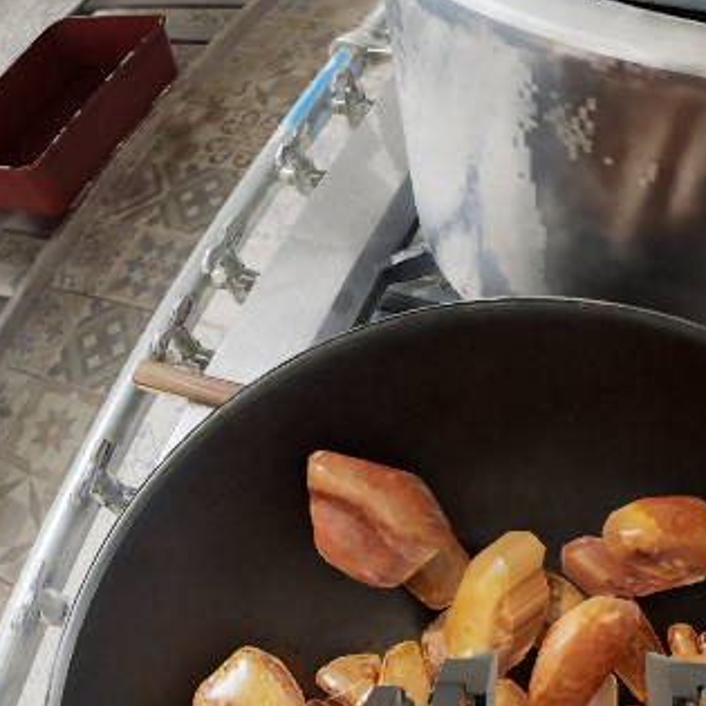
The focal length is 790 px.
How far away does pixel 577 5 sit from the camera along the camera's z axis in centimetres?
22.0

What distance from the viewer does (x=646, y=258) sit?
0.899 ft

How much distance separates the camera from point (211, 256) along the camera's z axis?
1.642 feet

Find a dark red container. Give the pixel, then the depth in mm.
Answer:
(41, 135), 1666 mm

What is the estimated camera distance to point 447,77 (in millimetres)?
269

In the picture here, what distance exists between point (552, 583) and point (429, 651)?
0.184 feet

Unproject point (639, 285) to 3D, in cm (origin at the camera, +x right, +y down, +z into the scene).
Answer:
(10.8, -2.9, 28.8)

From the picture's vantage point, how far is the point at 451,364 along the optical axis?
0.299 m

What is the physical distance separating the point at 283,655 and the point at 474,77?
235 mm

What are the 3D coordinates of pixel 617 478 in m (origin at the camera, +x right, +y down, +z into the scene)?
(0.108, 0.050, 0.307)

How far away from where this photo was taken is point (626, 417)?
0.295 meters

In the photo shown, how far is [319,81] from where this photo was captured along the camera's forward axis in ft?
2.055

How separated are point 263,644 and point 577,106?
0.236m

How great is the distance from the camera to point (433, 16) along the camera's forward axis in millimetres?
252
